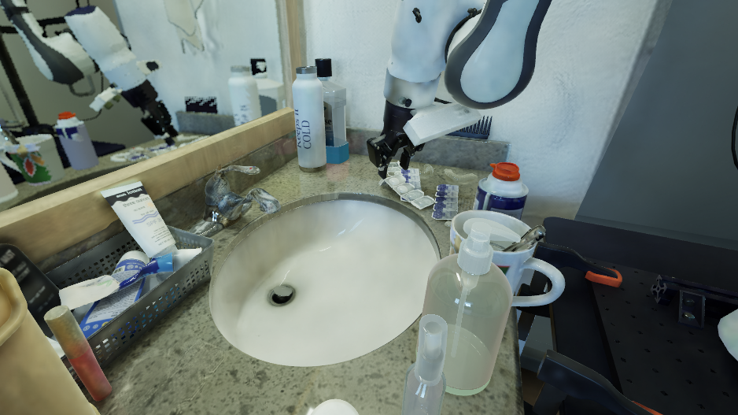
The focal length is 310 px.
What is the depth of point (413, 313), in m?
0.512
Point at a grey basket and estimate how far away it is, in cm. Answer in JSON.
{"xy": [153, 294], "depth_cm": 36.9}
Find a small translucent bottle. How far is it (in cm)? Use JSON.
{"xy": [429, 402], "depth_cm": 24.1}
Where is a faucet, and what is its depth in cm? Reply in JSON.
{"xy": [215, 189], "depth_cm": 56.2}
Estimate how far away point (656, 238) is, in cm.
54.1
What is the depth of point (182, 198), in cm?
57.0
